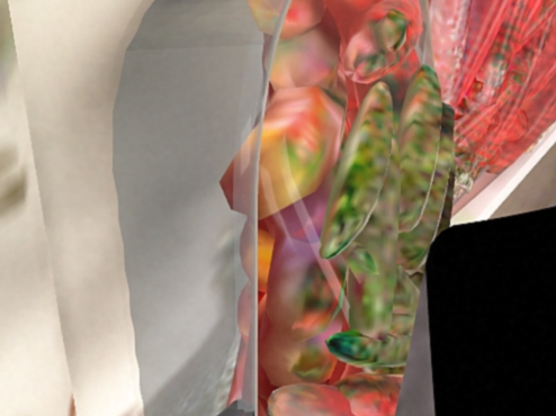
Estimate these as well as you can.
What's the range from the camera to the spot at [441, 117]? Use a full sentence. The distance between the lens and the spot at [441, 117] is 12.2 centimetres.
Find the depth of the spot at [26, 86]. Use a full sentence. Relative to the camera, the spot at [26, 86] sits at a depth of 15.1 centimetres.
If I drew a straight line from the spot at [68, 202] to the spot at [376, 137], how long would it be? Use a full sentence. The straight-line distance between the spot at [68, 202] and the spot at [376, 137] is 8.4 centimetres.
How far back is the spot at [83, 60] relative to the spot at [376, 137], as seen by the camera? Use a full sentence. The distance from the camera to the spot at [83, 60] exceeds that to the spot at [376, 137] by 5.6 centimetres.
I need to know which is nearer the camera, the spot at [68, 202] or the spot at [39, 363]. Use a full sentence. Depth-wise, of the spot at [68, 202] and the spot at [39, 363], the nearer is the spot at [39, 363].
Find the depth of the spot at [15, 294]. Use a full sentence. The distance between the lens and the spot at [15, 294] is 13.2 centimetres.
